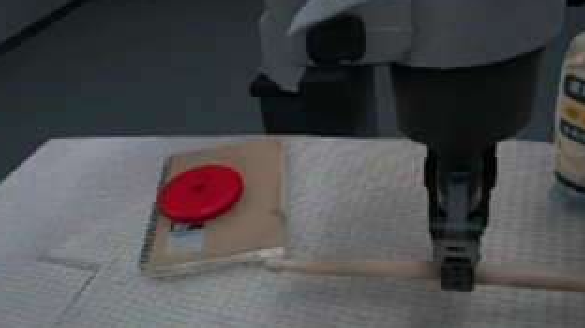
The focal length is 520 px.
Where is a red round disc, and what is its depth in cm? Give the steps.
Pixel: (212, 197)
Edges: (159, 208), (241, 180)
Size in the image = sqrt((241 - 159)^2 + (208 - 180)^2) = 87 px
True size: about 9.3 cm
Distance from the camera = focal length * true size / size in the image = 520 * 9.3 / 87 = 55.6 cm
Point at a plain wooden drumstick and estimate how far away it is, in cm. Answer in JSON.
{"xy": [430, 272], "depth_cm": 37.3}
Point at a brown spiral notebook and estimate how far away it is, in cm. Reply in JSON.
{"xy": [233, 231], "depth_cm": 52.6}
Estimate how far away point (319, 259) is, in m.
0.41
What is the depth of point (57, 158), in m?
0.77
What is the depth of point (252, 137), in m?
0.68
